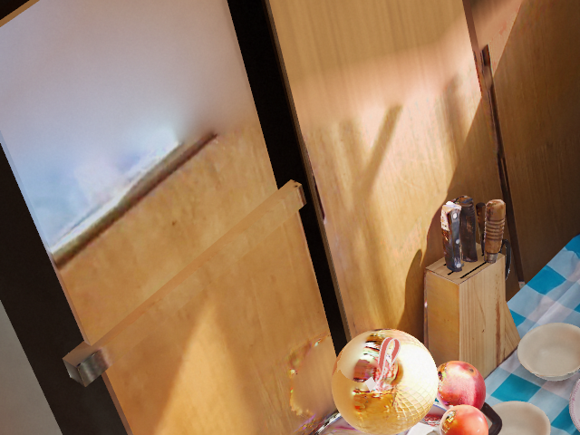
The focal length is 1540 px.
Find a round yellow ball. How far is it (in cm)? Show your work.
Position in the image: (365, 371)
Endpoints: (331, 381), (437, 381)
Span in the image = 437 − 331 = 106 px
Actual span ≈ 15.1 cm
Distance from the camera = focal length × actual span ÷ span in the image = 1540 × 15.1 ÷ 106 = 219.4 cm
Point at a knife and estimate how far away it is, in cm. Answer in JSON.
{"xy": [494, 231], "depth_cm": 227.6}
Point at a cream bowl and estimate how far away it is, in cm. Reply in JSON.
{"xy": [548, 352], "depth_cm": 239.9}
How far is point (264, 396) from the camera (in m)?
2.167
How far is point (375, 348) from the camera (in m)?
2.156
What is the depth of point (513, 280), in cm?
251.8
